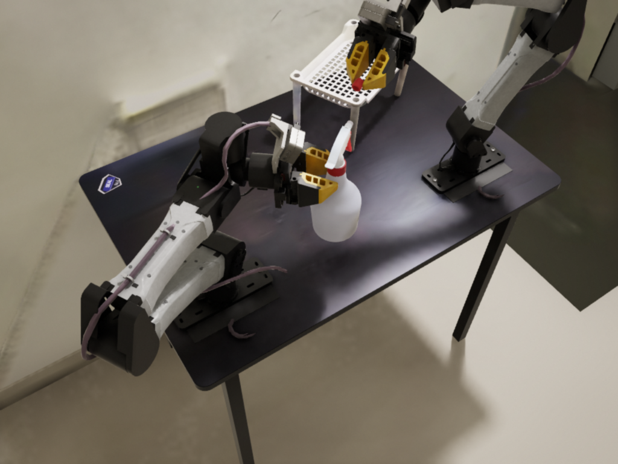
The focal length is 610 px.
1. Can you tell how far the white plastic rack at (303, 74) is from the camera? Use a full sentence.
Measured from the camera, the white plastic rack at (303, 74) is 1.38 m away.
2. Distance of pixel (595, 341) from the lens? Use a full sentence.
Judging by eye, pixel (595, 341) is 1.91 m from the camera.
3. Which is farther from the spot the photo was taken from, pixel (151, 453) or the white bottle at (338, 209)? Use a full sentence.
Comparing how far pixel (151, 453) and the white bottle at (338, 209) are from the camera, the farther is pixel (151, 453).
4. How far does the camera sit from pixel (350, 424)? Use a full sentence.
The photo places pixel (350, 424) at a depth of 1.73 m.
